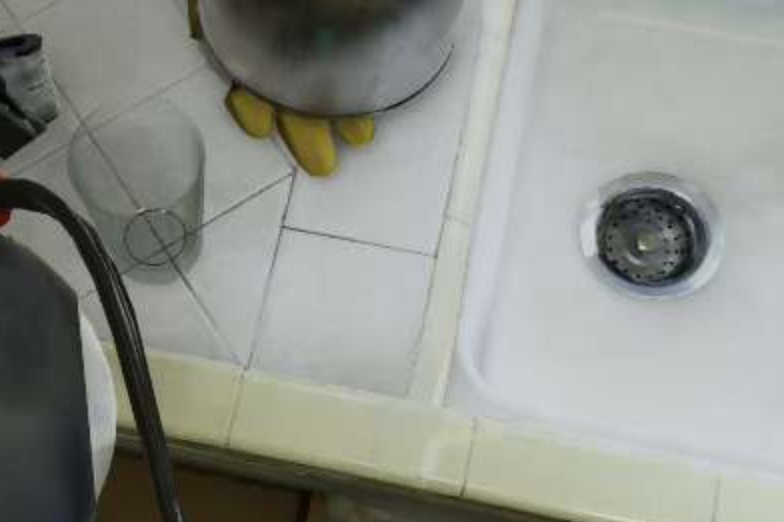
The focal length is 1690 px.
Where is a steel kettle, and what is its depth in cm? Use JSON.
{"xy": [331, 23], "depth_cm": 111.4}
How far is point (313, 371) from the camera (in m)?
1.14
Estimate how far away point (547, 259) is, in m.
1.35
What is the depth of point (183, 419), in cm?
112.0
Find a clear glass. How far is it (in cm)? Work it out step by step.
Pixel: (159, 241)
Opposite edges: (74, 190), (204, 190)
Span in the image = 204 - 74 = 130 px
Actual span ≈ 8.1 cm
Distance from the camera = focal length × actual span / span in the image = 1690 × 8.1 / 130 = 105.3 cm
